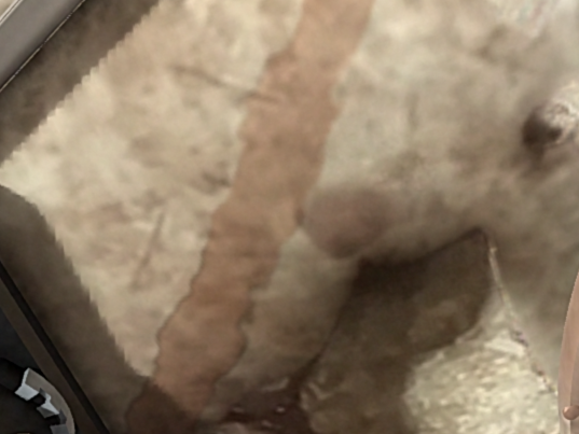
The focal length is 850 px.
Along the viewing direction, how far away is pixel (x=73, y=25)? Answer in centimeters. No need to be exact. About 25 cm from the camera.
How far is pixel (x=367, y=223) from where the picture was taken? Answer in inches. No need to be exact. About 12 in.
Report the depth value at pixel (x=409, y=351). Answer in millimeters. 329 mm.
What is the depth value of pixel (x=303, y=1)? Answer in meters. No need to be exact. It's 0.25 m away.
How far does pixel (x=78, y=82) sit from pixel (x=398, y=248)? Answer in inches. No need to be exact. I get 5 in.
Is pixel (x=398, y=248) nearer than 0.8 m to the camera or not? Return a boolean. True
